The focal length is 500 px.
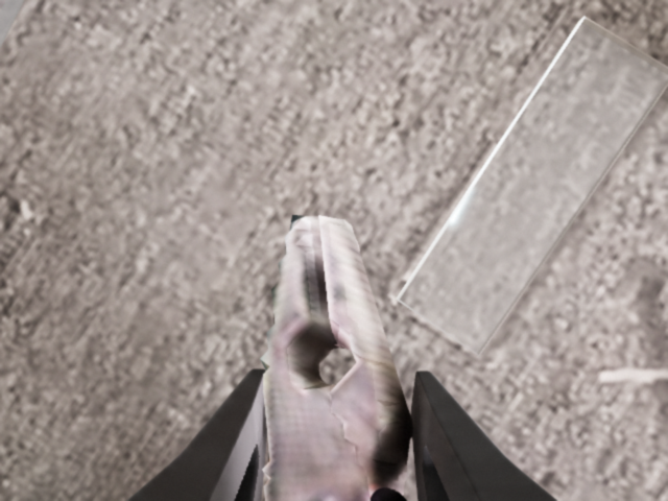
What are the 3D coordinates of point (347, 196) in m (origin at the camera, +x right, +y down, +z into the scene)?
(0.004, -0.016, 0.151)

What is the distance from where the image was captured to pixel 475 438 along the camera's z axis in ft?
0.255

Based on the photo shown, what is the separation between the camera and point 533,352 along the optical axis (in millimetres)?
151

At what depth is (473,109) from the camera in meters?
0.151

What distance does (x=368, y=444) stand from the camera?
0.101m

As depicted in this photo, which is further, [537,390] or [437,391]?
[537,390]

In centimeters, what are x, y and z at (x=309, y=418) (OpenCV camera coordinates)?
(-0.5, 3.4, 10.1)

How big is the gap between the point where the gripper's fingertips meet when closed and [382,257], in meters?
0.053

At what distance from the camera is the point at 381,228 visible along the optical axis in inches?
5.94

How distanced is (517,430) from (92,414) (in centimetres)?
12.8

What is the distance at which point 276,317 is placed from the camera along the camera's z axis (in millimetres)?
101

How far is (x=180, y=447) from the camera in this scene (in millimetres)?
150

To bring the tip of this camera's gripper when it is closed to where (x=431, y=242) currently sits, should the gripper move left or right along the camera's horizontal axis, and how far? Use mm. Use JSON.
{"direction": "right", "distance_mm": 28}

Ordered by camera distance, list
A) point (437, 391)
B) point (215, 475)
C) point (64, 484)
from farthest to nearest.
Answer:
point (64, 484)
point (437, 391)
point (215, 475)

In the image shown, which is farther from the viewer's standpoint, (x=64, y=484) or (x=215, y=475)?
(x=64, y=484)

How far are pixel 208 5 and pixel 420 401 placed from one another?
0.129 m

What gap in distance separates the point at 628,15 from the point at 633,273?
0.079 m

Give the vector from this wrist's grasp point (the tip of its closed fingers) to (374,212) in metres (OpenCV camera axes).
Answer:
(0.011, -0.042, 0.042)

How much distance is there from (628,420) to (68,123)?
0.192 m

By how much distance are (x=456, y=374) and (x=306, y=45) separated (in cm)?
10.9

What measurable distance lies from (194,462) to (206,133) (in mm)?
106

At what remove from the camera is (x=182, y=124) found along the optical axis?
151 millimetres

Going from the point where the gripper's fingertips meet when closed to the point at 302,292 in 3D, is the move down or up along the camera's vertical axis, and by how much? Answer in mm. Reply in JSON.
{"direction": "up", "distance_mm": 22}

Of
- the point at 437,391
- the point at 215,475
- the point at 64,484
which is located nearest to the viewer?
the point at 215,475

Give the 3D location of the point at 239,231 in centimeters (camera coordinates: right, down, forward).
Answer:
(-2.9, -0.6, 15.1)

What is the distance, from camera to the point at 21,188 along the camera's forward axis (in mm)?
151
